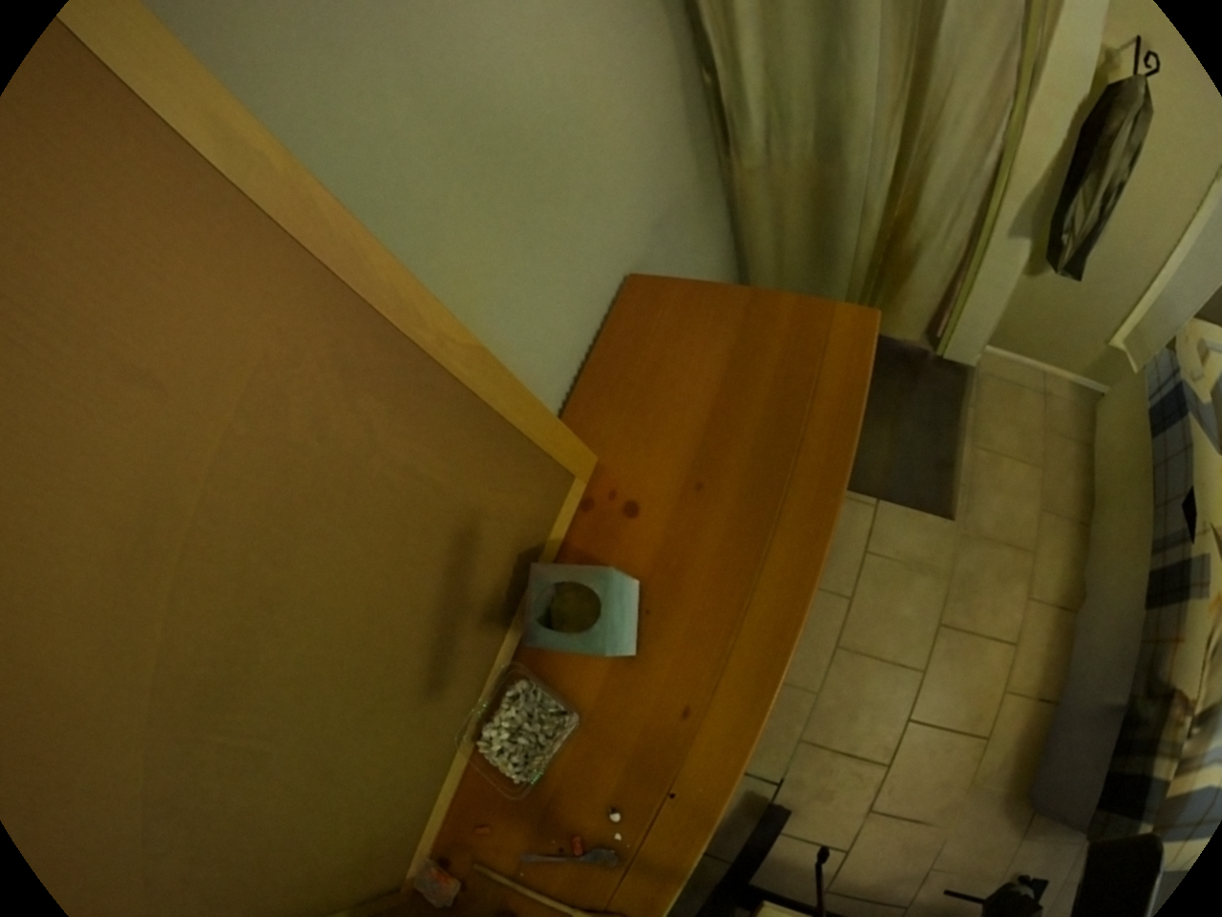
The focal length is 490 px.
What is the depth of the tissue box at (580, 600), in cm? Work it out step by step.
Actual size ≈ 11.0 cm
Edges: (578, 653), (583, 565)
Size in the image = √((583 − 578)² + (653 − 565)²) = 88 px
Depth = focal length × actual size ÷ size in the image = 490 × 11.0 ÷ 88 = 61.2 cm
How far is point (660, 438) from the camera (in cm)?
78.5
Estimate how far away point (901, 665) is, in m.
1.217
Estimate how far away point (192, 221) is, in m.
0.223
